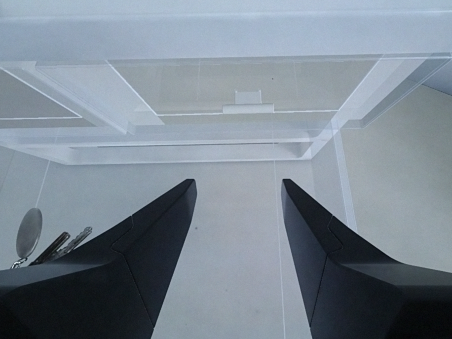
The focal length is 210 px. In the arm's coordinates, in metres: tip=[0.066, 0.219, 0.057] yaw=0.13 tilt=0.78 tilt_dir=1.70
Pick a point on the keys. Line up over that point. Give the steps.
Keys: at (26, 236)
Spot straight below the gripper: (245, 202)
Gap right in the image ≈ -0.186 m
Gap up in the image ≈ -0.028 m
Image right, in the arm's axes = (cos(yaw), sin(yaw)) = (cos(0.13), sin(0.13)) = (0.992, 0.130)
Image up, in the arm's axes = (-sin(yaw), cos(yaw)) = (-0.130, 0.992)
Move = gap right · image right + gap up · image up = -0.186 · (0.992, 0.130) + (-0.028) · (-0.130, 0.992) = (-0.181, -0.052) m
Target = tip + move = (0.066, 0.219) + (-0.181, -0.052) = (-0.115, 0.167) m
Distance to move = √((-0.181)² + (-0.052)²) = 0.188 m
Already lined up (within 0.02 m)? 0.188 ≥ 0.02, so no
